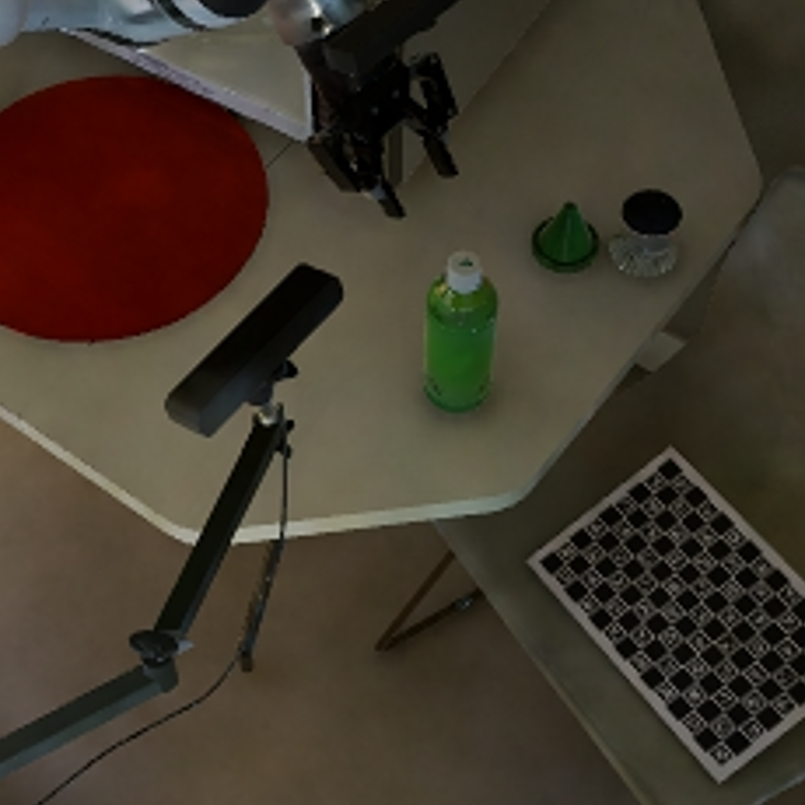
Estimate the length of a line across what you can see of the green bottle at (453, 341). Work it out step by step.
True size ≈ 6.3 cm
Endpoints: (424, 339), (493, 345)
Size in pixels = sqrt((493 - 424)^2 + (345 - 339)^2) = 69 px
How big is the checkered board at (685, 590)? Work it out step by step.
True size ≈ 29.7 cm
Endpoints: (605, 498), (798, 720)
Size in pixels = sqrt((798 - 605)^2 + (720 - 498)^2) = 294 px
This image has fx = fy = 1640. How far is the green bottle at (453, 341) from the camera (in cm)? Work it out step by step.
Depth = focal length * true size / size in pixels = 1640 * 6.3 / 69 = 149.7 cm
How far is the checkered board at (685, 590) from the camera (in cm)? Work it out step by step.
Depth = focal length * true size / size in pixels = 1640 * 29.7 / 294 = 165.7 cm
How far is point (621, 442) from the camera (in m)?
1.870
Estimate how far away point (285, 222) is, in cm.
176.7
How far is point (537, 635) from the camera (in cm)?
173.8
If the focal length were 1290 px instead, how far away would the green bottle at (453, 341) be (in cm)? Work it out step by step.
Depth = focal length * true size / size in pixels = 1290 * 6.3 / 69 = 117.8 cm
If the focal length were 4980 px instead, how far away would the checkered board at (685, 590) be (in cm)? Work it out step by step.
Depth = focal length * true size / size in pixels = 4980 * 29.7 / 294 = 503.1 cm
